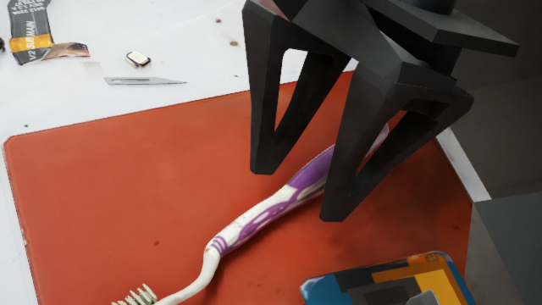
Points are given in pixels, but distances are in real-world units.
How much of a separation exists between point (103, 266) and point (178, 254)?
1.29 inches

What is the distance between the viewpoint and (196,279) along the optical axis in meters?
0.64

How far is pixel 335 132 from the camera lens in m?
0.73

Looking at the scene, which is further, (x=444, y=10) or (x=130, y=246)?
(x=130, y=246)

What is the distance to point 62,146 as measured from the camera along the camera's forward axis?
28.55 inches

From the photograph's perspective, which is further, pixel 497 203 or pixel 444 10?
pixel 444 10

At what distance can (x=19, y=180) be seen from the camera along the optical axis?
70.7 cm

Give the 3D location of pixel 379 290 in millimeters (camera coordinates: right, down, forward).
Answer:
(46, 58, 638)

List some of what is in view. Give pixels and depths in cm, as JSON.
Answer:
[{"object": "small thin scalpel blade", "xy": [159, 81], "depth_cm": 76.4}]

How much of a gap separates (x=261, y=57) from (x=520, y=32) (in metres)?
1.24

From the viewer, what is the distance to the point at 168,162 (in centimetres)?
71.5

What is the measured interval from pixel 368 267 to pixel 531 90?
1.27 meters

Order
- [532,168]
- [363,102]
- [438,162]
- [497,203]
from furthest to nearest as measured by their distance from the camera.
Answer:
[532,168] → [438,162] → [363,102] → [497,203]

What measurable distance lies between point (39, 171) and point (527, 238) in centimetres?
41.1

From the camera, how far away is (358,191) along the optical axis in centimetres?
65.5

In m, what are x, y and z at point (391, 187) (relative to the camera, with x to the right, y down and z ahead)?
(0.055, 0.016, 0.698)

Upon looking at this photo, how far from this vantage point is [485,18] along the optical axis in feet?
5.95

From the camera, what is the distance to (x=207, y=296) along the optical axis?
2.126 ft
